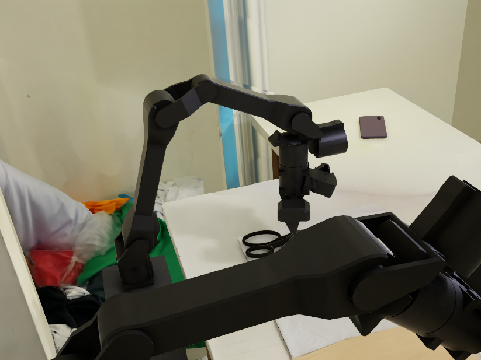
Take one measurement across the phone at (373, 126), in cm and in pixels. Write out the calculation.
Physical span ≈ 7.2 cm
Edges: (360, 127), (385, 126)
Span in pixels = √((385 - 360)² + (127 - 126)²) = 25 px
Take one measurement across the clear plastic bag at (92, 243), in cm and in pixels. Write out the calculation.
Physical span ≈ 19.3 cm
Edges: (82, 257), (108, 223)
Span in pixels = √((108 - 82)² + (257 - 223)²) = 43 px
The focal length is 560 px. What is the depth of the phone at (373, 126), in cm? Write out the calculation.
Distance from the camera = focal length × physical span / span in pixels = 560 × 7.2 / 25 = 161.3 cm
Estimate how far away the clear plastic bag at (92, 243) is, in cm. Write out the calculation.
Distance from the camera = focal length × physical span / span in pixels = 560 × 19.3 / 43 = 251.3 cm
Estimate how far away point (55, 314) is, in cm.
212.0
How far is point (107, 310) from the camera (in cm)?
42.3
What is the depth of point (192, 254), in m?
1.22
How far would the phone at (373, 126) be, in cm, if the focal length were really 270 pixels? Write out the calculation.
Distance from the camera = focal length × physical span / span in pixels = 270 × 7.2 / 25 = 77.8 cm
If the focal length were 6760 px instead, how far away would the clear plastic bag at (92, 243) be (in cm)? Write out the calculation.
Distance from the camera = focal length × physical span / span in pixels = 6760 × 19.3 / 43 = 3034.1 cm
